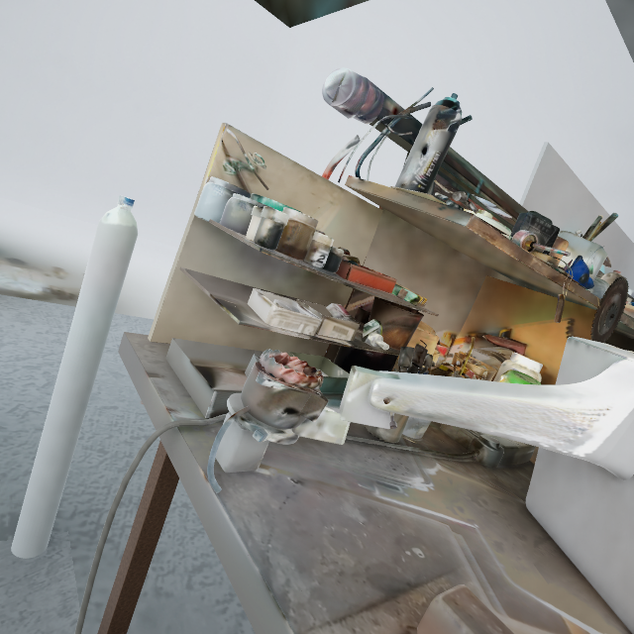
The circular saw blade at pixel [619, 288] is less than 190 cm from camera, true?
yes
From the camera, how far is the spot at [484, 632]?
26.3 cm
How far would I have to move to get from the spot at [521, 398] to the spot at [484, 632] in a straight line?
20.9 cm
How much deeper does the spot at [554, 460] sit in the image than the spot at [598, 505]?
8.1 cm
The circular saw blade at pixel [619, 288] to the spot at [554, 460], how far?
66.2 cm
